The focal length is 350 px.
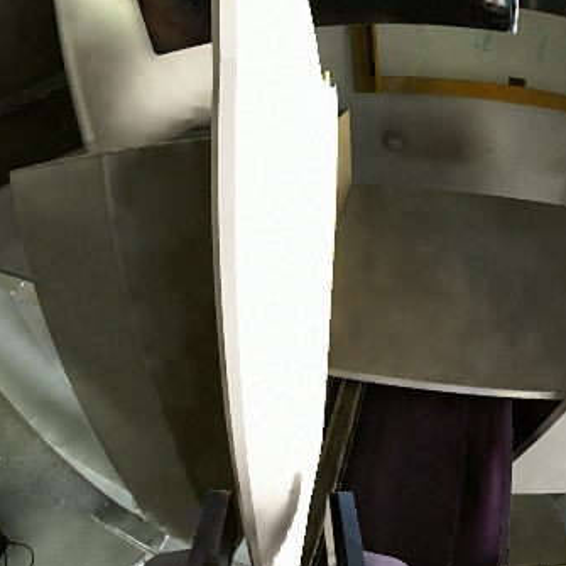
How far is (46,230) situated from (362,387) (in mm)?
374

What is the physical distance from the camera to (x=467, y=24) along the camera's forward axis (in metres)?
0.236

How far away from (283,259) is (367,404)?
377 mm

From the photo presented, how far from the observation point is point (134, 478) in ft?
0.511

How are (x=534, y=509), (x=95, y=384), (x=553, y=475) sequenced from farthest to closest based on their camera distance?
(x=534, y=509)
(x=553, y=475)
(x=95, y=384)

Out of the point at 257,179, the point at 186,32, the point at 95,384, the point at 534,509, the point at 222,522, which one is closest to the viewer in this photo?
the point at 257,179

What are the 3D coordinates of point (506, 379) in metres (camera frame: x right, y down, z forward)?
(0.251, 0.112, 0.331)

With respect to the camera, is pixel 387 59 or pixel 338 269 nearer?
pixel 338 269

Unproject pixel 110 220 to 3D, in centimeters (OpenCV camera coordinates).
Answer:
(-4.5, -1.6, 8.2)

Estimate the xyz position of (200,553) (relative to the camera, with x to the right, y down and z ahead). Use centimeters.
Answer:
(-2.2, 7.2, 7.2)

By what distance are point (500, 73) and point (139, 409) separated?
1.029 m

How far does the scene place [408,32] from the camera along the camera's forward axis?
70.7cm

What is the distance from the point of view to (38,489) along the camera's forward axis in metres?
0.874

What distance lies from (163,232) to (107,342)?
4.2 cm

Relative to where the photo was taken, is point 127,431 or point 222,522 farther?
point 127,431

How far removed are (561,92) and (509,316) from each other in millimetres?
756

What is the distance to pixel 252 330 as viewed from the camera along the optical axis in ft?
0.162

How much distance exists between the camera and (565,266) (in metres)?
0.434

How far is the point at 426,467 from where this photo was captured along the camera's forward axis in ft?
1.019

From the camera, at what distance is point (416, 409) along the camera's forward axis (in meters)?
0.363

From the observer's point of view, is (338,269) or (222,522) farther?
(338,269)

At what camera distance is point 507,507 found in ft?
0.837
